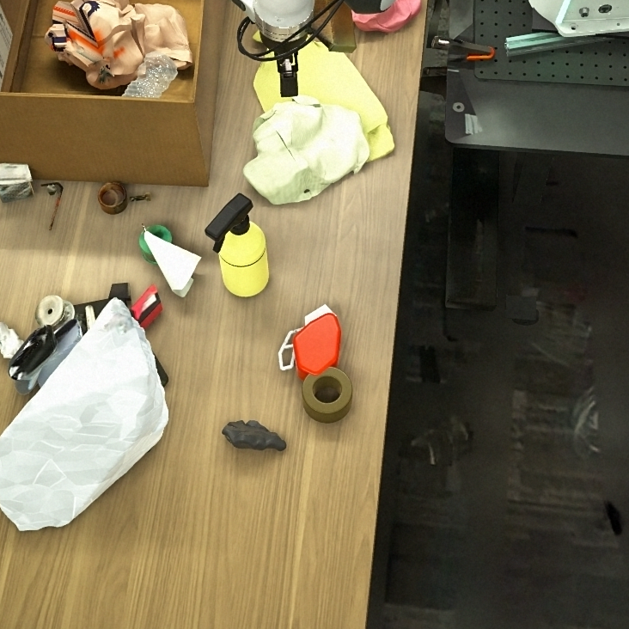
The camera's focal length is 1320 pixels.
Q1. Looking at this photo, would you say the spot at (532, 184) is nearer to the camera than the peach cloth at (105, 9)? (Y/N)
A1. N.

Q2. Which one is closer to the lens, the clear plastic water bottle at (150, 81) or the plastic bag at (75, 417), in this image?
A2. plastic bag

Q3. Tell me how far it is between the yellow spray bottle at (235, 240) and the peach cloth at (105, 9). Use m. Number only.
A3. 0.52

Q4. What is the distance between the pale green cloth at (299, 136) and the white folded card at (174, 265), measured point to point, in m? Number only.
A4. 0.31

